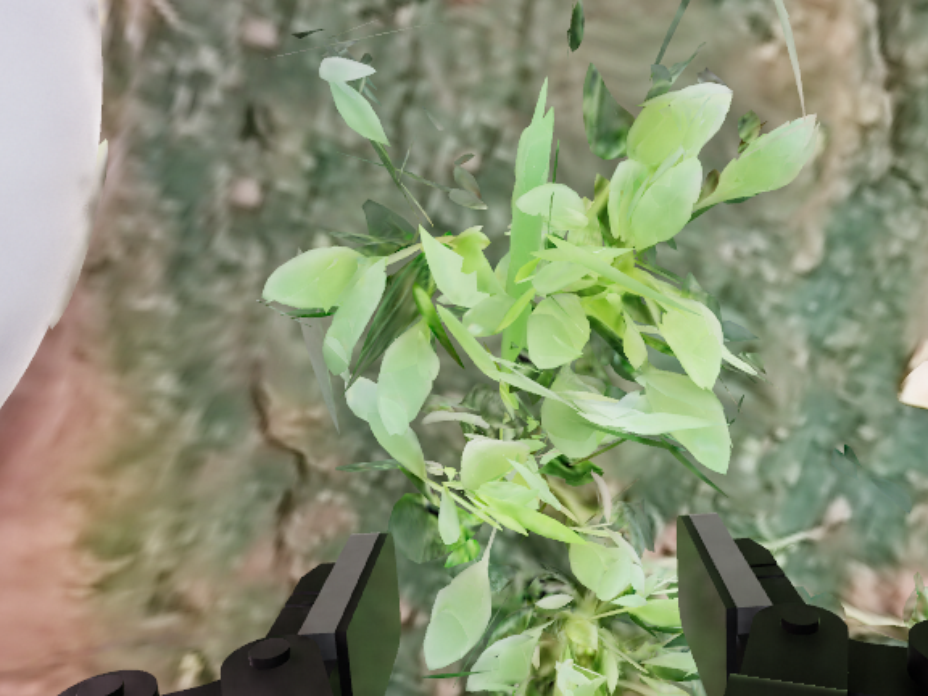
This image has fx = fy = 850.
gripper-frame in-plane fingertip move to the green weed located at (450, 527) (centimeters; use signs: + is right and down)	(-2.2, 1.8)
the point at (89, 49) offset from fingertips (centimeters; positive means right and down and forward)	(-7.6, -9.2, 1.4)
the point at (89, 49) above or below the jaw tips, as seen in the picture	above
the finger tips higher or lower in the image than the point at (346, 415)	lower
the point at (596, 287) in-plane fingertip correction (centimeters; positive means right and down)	(1.7, -4.2)
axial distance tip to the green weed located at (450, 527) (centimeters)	6.7
